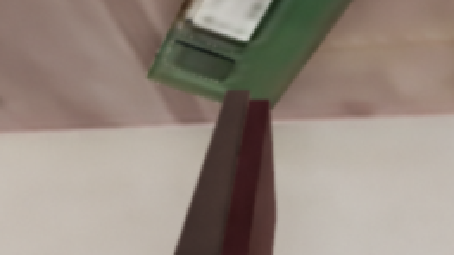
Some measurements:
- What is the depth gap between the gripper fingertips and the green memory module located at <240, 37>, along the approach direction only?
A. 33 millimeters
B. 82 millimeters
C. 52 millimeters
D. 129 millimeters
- C.
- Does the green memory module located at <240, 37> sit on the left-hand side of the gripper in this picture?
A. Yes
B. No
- A.
